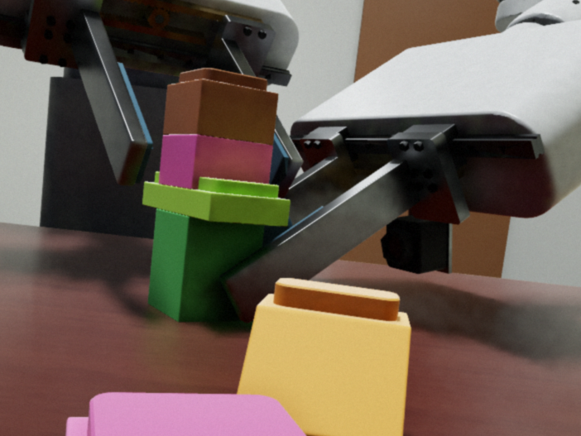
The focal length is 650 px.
(1) Range to the lime green flat plate @ (x=202, y=206)? Answer in cm.
Solution: 22.1
(2) Range to the spot at pixel (x=231, y=105)? Answer in cm.
Solution: 23.5
(3) Range to the brown brick @ (x=205, y=113)? Answer in cm.
Solution: 23.0
(4) Range to the pink brick @ (x=223, y=157)? Answer in cm.
Solution: 23.5
(5) Range to the spot at pixel (x=567, y=189)? Answer in cm.
Solution: 24.3
